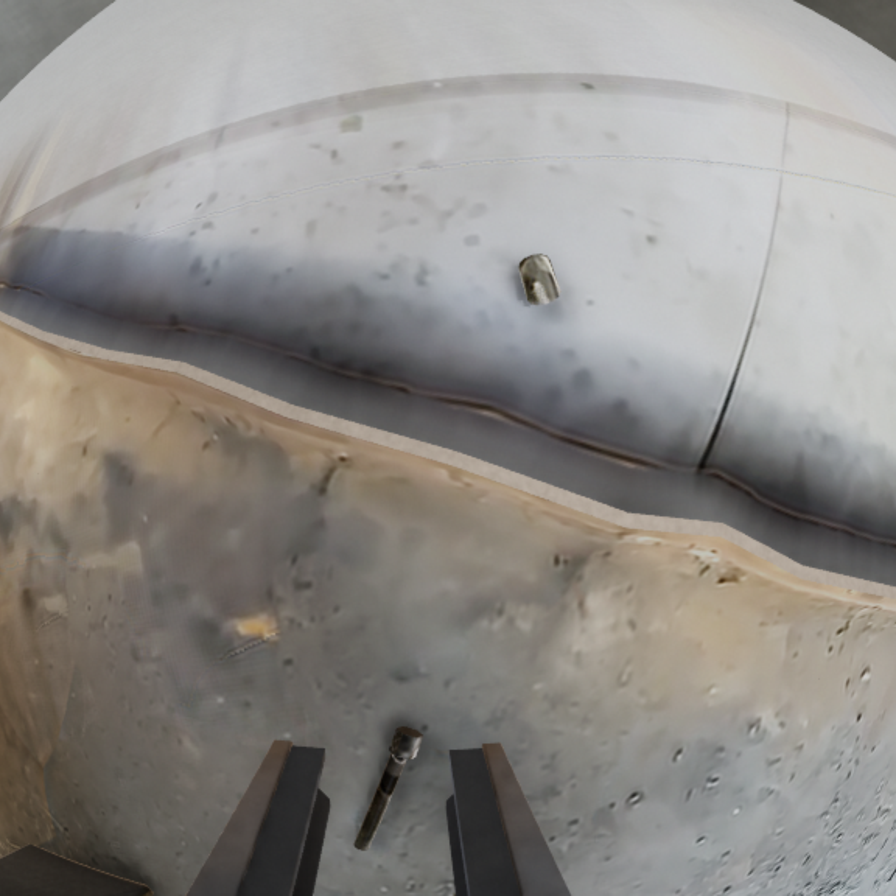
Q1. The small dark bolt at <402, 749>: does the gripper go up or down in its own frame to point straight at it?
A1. down

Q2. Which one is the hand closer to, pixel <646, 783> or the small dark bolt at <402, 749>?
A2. small dark bolt at <402, 749>

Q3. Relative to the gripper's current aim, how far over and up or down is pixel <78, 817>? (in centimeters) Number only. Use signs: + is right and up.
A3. [-14.4, -9.3]

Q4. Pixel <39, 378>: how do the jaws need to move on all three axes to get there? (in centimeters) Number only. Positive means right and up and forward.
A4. [-18.7, 11.1, 11.0]

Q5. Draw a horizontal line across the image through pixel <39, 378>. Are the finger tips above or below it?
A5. below

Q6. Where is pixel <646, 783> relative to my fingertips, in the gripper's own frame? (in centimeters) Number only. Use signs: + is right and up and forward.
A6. [8.8, -4.0, 3.0]

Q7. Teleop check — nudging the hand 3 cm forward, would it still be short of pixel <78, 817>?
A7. yes

